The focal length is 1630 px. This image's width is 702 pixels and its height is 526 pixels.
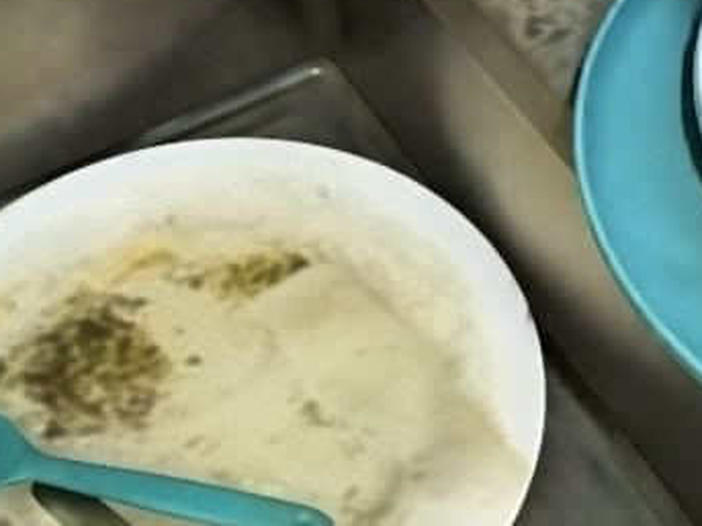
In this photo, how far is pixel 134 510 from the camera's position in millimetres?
610

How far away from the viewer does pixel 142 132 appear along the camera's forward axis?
0.747m

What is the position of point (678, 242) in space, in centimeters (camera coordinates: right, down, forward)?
(9.2, -0.6, 46.3)

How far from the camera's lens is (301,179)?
694 mm

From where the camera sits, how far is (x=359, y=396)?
633 mm

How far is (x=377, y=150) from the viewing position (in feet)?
2.410

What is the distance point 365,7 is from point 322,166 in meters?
0.069

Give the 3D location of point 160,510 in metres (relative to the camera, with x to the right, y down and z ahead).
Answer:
(-0.070, 0.092, 0.599)

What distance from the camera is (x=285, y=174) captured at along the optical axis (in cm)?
69.6

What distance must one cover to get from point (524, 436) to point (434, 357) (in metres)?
0.058

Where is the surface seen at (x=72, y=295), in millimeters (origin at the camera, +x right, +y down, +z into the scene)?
(-117, 14, 682)

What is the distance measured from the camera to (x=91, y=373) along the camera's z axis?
654mm

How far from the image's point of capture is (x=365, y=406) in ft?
2.064

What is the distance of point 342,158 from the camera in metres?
0.695
